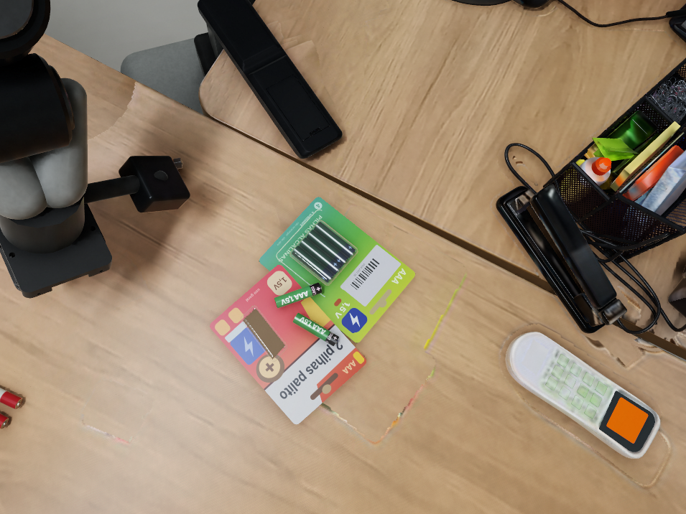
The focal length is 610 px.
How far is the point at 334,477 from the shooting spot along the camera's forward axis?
530 millimetres

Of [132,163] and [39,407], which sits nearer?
[132,163]

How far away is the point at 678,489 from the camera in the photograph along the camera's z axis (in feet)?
1.815

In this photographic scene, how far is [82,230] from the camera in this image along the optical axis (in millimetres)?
454

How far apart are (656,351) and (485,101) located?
0.980 ft

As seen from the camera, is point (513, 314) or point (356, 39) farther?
point (356, 39)

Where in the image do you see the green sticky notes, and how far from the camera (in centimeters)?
(613, 145), 59.1 centimeters

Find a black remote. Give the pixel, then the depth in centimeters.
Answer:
(251,34), 61.0 centimeters

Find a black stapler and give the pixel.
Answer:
(559,251)

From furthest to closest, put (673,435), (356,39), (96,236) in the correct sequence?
(356,39), (673,435), (96,236)

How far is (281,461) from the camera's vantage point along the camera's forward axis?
53.0cm

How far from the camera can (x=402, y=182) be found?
0.605 metres

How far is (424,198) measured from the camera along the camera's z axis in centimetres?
60.2

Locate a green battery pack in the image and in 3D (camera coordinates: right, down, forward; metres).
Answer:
(338, 251), at (-0.004, -0.005, 0.567)

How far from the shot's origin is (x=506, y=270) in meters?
0.591

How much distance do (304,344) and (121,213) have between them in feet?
0.698

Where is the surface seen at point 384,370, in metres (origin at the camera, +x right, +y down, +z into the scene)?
(0.038, 0.104, 0.557)

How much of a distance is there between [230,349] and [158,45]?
112.5cm

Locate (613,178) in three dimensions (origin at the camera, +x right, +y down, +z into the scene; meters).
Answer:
(0.256, -0.075, 0.578)

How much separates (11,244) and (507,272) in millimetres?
427

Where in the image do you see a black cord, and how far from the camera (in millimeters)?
[655,238], 518 millimeters

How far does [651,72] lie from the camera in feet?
2.173
